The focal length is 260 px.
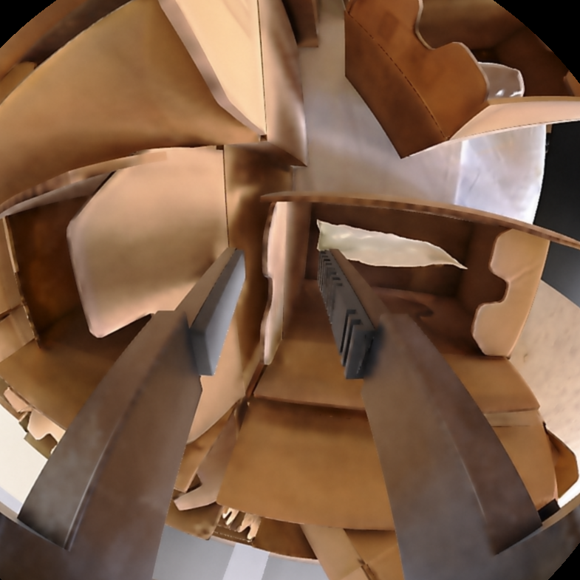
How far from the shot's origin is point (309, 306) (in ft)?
0.716

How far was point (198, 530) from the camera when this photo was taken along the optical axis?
142 millimetres

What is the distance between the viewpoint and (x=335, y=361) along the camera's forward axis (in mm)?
145

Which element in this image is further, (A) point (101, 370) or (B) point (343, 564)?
(A) point (101, 370)

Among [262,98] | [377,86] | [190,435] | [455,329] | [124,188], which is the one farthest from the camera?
[455,329]

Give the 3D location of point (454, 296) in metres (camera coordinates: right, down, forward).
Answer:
(0.180, 0.004, 0.251)

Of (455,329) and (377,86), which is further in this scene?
(455,329)

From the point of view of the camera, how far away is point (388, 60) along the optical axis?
0.099 metres

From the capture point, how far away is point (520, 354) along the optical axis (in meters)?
0.871

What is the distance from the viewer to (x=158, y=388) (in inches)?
1.20

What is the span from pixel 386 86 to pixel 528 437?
253 millimetres

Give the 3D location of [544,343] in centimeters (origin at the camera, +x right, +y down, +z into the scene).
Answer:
(122.2, 21.5, 82.2)

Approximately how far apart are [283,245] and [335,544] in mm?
174

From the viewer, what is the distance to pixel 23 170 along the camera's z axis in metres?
0.078

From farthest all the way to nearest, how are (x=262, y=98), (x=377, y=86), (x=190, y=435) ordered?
(x=377, y=86), (x=190, y=435), (x=262, y=98)

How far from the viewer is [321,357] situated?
150 mm

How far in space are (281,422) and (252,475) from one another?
0.117 feet

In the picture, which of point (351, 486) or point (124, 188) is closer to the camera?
point (124, 188)

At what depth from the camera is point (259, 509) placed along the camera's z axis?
0.295 ft

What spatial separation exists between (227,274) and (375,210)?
0.205 meters

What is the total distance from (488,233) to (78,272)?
0.272 metres

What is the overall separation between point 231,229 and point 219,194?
0.056ft

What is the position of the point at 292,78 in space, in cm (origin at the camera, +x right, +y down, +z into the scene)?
(0.4, -14.6, 14.1)
